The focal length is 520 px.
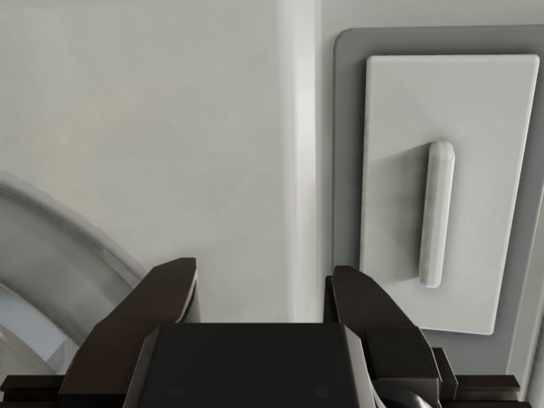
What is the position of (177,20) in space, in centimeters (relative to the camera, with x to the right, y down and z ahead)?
(-2.8, -5.5, 15.5)

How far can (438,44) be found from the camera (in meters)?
0.16

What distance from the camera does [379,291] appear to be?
0.12 m

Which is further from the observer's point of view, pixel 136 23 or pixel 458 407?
pixel 136 23

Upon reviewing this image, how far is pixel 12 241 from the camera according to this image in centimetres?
18.5

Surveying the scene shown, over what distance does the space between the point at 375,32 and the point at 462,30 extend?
0.03 meters

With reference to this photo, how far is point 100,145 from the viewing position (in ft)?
0.59

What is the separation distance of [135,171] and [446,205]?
4.11 inches

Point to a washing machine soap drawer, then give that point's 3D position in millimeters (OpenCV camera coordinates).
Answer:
(450,177), at (54, -8, 157)

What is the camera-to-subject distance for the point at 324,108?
0.17 metres

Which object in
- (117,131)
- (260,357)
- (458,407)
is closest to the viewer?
(260,357)

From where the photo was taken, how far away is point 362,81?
0.17 metres

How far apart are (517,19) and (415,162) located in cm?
5.1

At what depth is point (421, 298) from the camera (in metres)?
0.19

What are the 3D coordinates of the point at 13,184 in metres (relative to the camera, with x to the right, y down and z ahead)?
(-0.097, -0.007, 0.194)

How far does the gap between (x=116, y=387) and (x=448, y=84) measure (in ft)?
0.41

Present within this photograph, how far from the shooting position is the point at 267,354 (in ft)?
0.20

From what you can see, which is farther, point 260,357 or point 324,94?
point 324,94
